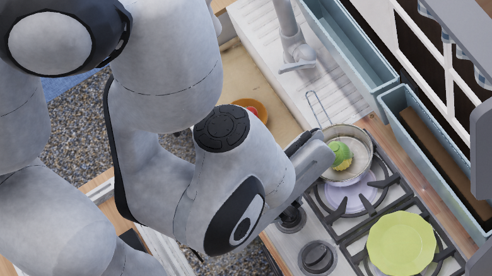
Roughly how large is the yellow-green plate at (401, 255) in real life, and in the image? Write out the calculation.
Actual size ~ 9.7 cm
Opposite edges: (377, 268), (425, 220)
Apparent size = sqrt((425 - 377)**2 + (268 - 220)**2) = 68 px
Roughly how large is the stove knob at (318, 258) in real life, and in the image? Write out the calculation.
Actual size ~ 4.8 cm
Opposite edges: (300, 258), (333, 258)
Apparent size = 333 - 300 = 33 px
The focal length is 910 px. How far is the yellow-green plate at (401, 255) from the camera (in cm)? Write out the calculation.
Depth = focal length * actual size / apparent size = 910 * 9.7 / 68 = 129.8 cm
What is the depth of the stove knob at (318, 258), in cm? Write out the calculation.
Depth = focal length * actual size / apparent size = 910 * 4.8 / 33 = 132.4 cm
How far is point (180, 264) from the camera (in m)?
1.363
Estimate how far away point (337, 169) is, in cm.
135.2
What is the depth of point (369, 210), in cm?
132.4
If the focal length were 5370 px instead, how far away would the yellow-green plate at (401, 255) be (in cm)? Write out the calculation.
Depth = focal length * actual size / apparent size = 5370 * 9.7 / 68 = 766.0 cm
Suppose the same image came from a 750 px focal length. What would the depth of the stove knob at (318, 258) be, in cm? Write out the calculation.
Depth = focal length * actual size / apparent size = 750 * 4.8 / 33 = 109.1 cm
